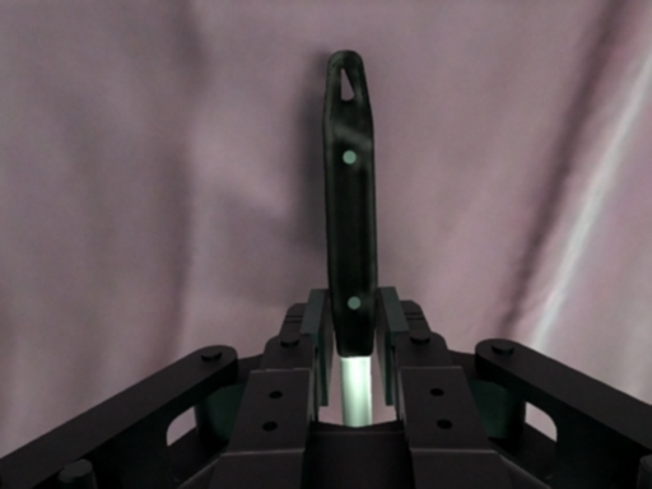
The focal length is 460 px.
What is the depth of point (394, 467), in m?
0.074
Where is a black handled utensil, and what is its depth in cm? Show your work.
Pixel: (353, 236)
Edges: (326, 238), (376, 237)
Size in pixels = √((376 − 326)² + (238 − 237)²) = 50 px
Real size ≈ 1.6 cm
Depth = focal length × real size ÷ size in pixels = 460 × 1.6 ÷ 50 = 14.7 cm
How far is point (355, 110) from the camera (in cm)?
14.2
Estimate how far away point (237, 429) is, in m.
0.075
